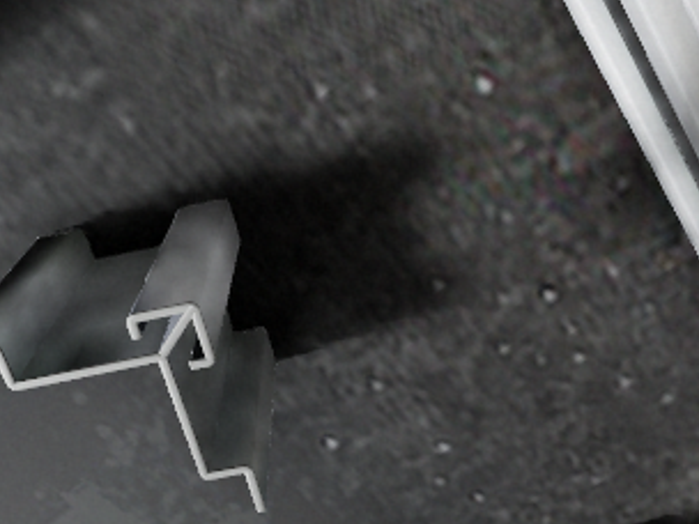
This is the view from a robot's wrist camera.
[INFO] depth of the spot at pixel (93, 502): 0.217 m
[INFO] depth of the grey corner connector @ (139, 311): 0.131 m
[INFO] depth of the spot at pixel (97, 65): 0.168 m
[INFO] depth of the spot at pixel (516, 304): 0.198 m
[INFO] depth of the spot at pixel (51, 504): 0.217 m
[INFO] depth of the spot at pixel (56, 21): 0.164 m
